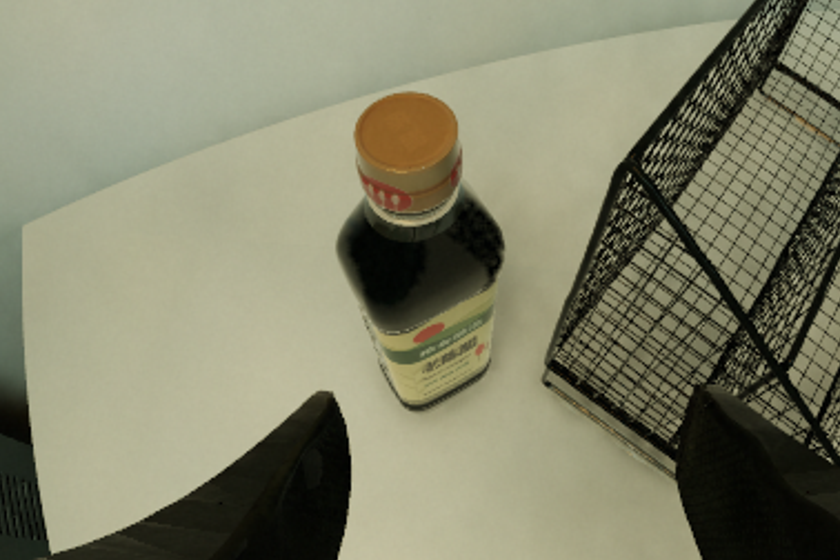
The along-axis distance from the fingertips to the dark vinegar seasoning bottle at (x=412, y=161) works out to 8 cm.
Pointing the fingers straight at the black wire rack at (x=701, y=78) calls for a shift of 7 cm to the right and 6 cm up.
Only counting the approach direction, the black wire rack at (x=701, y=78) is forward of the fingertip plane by 12 cm.
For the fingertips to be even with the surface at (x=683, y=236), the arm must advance 9 cm.
